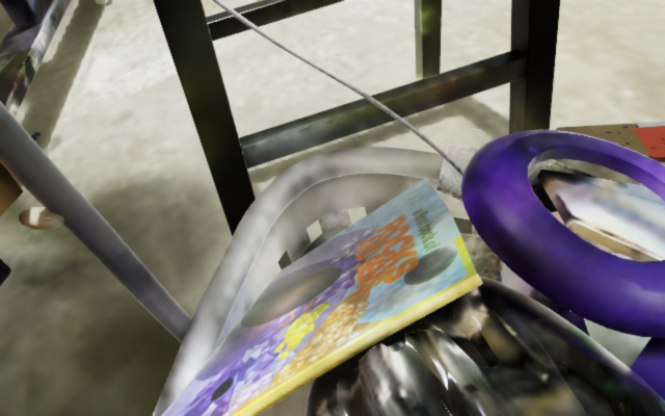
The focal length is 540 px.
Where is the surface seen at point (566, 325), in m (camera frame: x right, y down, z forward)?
(0.132, 0.066, 0.305)

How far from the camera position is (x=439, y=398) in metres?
0.267

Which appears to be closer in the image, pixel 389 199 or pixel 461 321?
pixel 461 321

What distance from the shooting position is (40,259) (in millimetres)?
840

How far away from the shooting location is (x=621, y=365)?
28.0cm

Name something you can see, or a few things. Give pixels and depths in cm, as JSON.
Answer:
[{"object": "book", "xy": [411, 269], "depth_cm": 34.0}, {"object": "black stool", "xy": [212, 115], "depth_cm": 50.1}, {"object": "purple looped handle", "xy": [516, 240], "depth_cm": 32.5}]

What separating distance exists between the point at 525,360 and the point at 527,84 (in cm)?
42.5

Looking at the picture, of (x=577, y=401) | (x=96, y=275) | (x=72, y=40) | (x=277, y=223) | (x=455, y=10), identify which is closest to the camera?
(x=577, y=401)

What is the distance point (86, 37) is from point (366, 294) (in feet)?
3.733

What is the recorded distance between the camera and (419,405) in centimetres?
26.8

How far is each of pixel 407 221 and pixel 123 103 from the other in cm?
81.8

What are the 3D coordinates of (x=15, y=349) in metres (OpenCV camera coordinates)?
(-0.439, 0.196, 0.747)

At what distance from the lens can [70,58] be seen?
3.862 feet

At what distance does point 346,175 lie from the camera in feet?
1.893

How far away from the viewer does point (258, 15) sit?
748mm

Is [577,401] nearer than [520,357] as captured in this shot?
Yes

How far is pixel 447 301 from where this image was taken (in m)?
0.286

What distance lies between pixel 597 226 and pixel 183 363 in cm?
34.0
